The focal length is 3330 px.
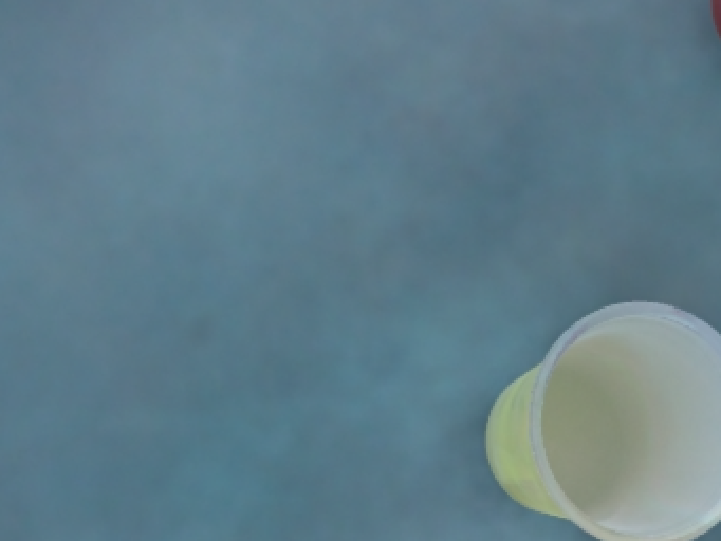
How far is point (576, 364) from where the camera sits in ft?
3.504

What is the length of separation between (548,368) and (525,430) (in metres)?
0.029

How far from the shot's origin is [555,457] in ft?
3.524

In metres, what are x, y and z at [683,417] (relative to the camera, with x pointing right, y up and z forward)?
(0.101, -0.046, 1.043)

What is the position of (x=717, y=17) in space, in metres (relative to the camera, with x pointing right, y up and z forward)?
(0.119, 0.084, 1.103)

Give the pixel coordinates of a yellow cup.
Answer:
(673, 449)

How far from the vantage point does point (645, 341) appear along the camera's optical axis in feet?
3.377

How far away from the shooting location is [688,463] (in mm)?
1037

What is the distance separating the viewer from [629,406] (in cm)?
107.2

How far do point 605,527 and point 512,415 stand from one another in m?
0.052

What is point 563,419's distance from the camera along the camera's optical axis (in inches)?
42.38

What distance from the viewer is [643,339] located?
3.372 feet

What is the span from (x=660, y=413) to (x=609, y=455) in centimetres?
3.2

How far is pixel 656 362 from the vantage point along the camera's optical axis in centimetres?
104.0
